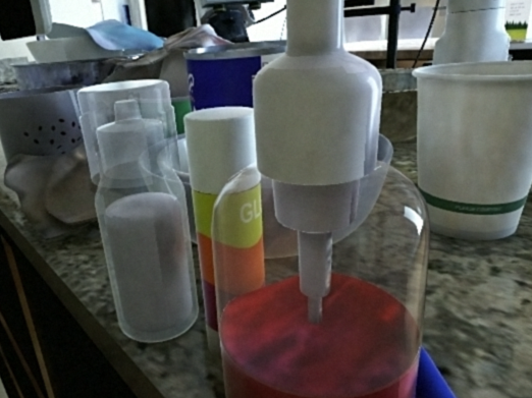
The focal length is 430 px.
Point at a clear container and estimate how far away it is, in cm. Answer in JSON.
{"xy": [118, 164], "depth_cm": 18.2}
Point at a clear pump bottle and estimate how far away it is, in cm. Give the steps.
Location: (305, 389)
Endpoints: (218, 319), (423, 314)
Span in pixels = √((423 - 218)² + (319 - 314)²) = 205 px
True span ≈ 6.5 cm
Depth = focal length · true span / span in pixels = 430 · 6.5 / 205 = 13.6 cm
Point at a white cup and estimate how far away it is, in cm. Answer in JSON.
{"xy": [471, 185], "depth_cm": 27.2}
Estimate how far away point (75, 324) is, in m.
0.309
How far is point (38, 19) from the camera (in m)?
0.184
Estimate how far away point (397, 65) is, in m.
2.013
